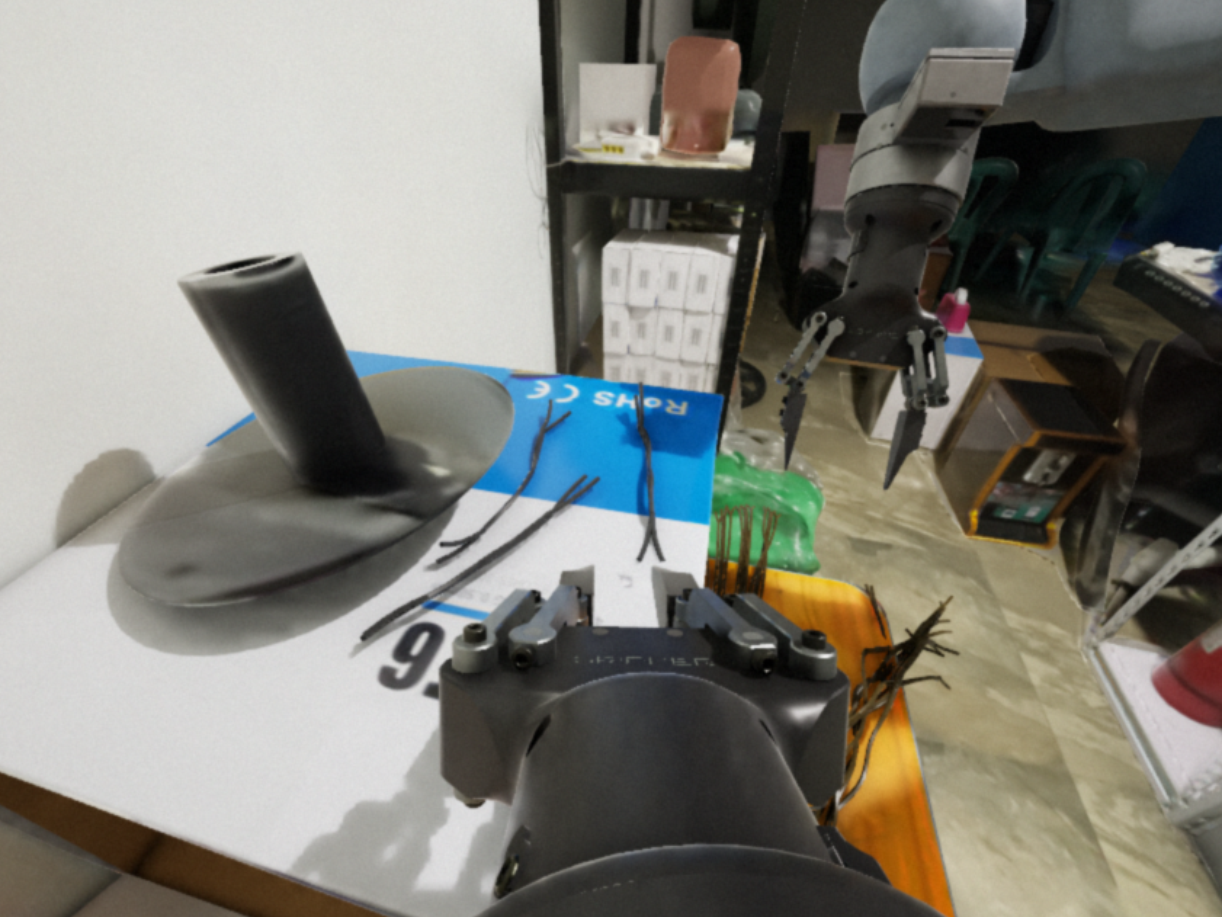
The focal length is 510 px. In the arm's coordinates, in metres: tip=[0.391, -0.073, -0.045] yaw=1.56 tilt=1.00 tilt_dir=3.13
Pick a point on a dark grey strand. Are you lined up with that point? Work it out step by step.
Dark grey strand: pixel (545, 518)
Going straight down, the gripper lands at: (619, 627)
Offset right in the picture ≈ -0.045 m
Offset up in the picture ≈ 0.072 m
Picture right, in the arm's axes = (cos(yaw), sin(yaw)) = (cos(1.56), sin(1.56)) = (0.011, 1.000)
Picture up, in the arm's axes = (-sin(yaw), cos(yaw)) = (-1.000, 0.011)
Move = offset right × picture right + offset up × picture up = -0.045 × (0.011, 1.000) + 0.072 × (-1.000, 0.011) = (-0.072, -0.044) m
Goal = tip + move = (0.391, -0.073) + (-0.072, -0.044) = (0.319, -0.117) m
Distance to move = √((-0.072)² + (-0.044)²) = 0.084 m
Lined up (within 0.02 m)? 0.084 ≥ 0.02, so no
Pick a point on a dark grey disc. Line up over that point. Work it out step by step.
Dark grey disc: pixel (390, 474)
Going straight down, the gripper lands at: (619, 627)
Offset right in the picture ≈ -0.133 m
Offset up in the picture ≈ 0.073 m
Picture right, in the arm's axes = (cos(yaw), sin(yaw)) = (cos(1.56), sin(1.56)) = (0.011, 1.000)
Picture up, in the arm's axes = (-sin(yaw), cos(yaw)) = (-1.000, 0.011)
Move = offset right × picture right + offset up × picture up = -0.133 × (0.011, 1.000) + 0.073 × (-1.000, 0.011) = (-0.074, -0.132) m
Goal = tip + move = (0.391, -0.073) + (-0.074, -0.132) = (0.317, -0.205) m
Distance to move = √((-0.074)² + (-0.132)²) = 0.151 m
Lined up already (within 0.02 m)? 0.151 ≥ 0.02, so no
